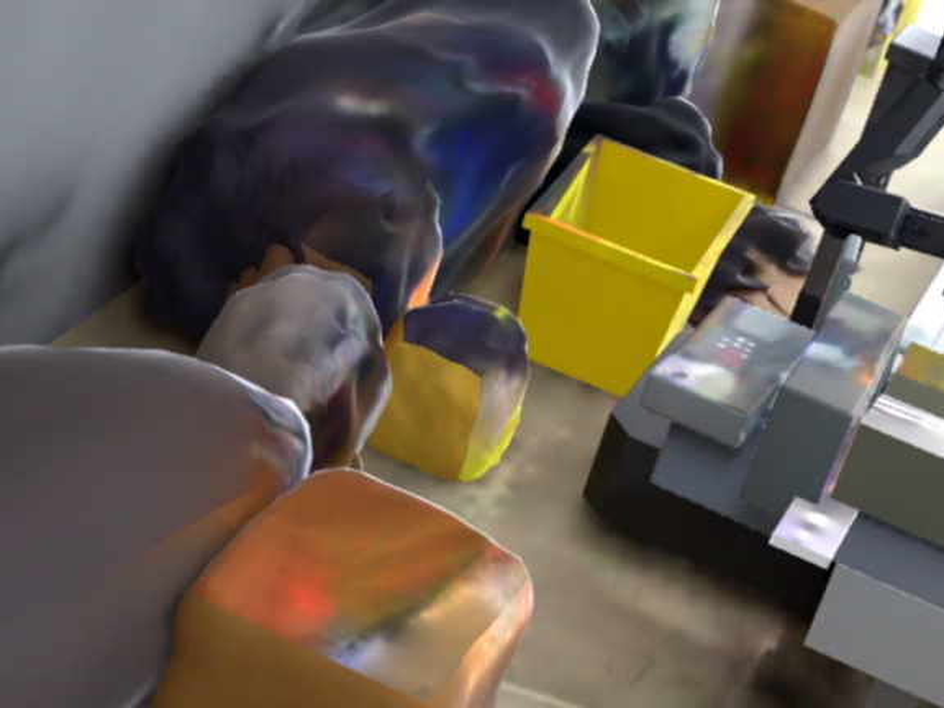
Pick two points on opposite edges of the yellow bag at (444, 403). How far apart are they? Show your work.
True size ≈ 38.9 cm
Opposite edges: (427, 473), (472, 296)
Apparent size = √((472 − 427)² + (473 − 296)²) = 183 px
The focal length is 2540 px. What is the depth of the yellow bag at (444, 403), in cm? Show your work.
Depth = focal length × true size ÷ apparent size = 2540 × 38.9 ÷ 183 = 539.9 cm
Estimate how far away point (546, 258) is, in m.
5.767
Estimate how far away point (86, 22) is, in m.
4.837
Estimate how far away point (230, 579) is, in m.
4.028
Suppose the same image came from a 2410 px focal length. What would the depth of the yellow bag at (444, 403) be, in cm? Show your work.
Depth = focal length × true size ÷ apparent size = 2410 × 38.9 ÷ 183 = 512.3 cm
